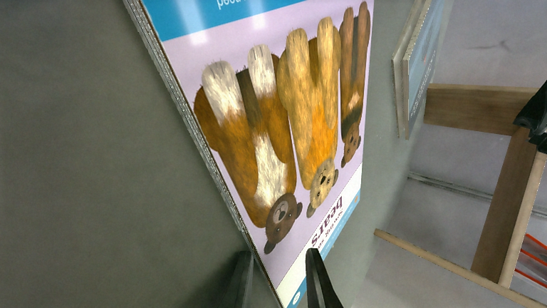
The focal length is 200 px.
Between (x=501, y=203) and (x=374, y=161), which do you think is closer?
(x=374, y=161)

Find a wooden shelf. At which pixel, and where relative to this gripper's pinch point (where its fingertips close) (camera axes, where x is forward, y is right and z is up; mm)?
(506, 240), offset (258, 424, -96)

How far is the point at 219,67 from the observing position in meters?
0.065

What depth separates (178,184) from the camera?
0.238ft

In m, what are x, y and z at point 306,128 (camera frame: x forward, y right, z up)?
(0.116, 0.019, 0.014)

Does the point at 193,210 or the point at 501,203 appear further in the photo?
the point at 501,203

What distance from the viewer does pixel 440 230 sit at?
0.659 m

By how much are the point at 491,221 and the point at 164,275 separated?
27.47 inches

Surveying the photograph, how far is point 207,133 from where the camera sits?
6.9 centimetres

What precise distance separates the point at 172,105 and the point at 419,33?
0.269 meters

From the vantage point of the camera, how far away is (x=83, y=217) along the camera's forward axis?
54 millimetres

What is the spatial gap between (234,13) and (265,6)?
15 millimetres

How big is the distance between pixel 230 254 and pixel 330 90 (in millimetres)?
109

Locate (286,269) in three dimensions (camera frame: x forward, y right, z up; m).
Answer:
(0.146, 0.009, -0.082)

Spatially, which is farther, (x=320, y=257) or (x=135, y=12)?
(x=320, y=257)

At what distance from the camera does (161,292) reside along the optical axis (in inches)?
3.11

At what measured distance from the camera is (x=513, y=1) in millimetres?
470

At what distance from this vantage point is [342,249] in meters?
0.284
